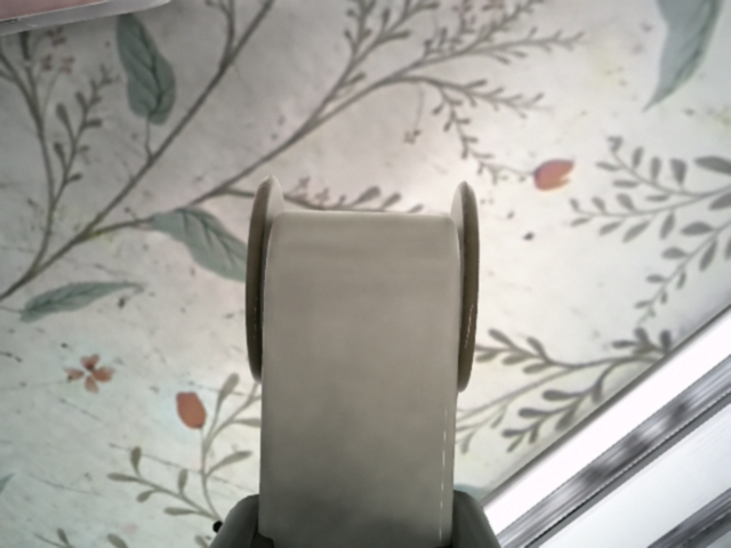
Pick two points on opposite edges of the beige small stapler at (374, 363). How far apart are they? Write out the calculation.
True span ~ 2.6 cm
Opposite edges: (247, 360), (471, 367)
Apparent span = sqrt((471 - 247)**2 + (367 - 360)**2) = 224 px
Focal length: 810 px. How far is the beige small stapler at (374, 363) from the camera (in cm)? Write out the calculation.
Distance = focal length * true span / apparent span = 810 * 2.6 / 224 = 9.4 cm
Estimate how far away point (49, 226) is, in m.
0.18
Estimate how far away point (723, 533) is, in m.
0.21
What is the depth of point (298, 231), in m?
0.09
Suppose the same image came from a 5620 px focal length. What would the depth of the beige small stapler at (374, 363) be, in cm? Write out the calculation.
Distance = focal length * true span / apparent span = 5620 * 2.6 / 224 = 65.2 cm
